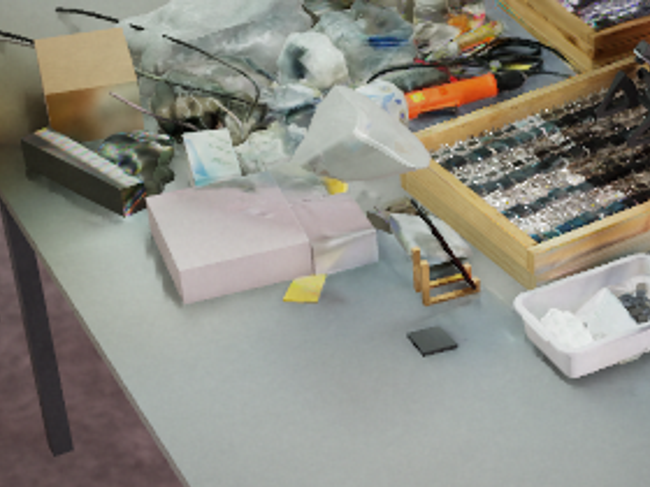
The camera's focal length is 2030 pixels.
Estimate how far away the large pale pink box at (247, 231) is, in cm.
305.2
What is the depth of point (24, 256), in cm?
371.6
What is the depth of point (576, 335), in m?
2.88
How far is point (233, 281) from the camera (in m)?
3.04
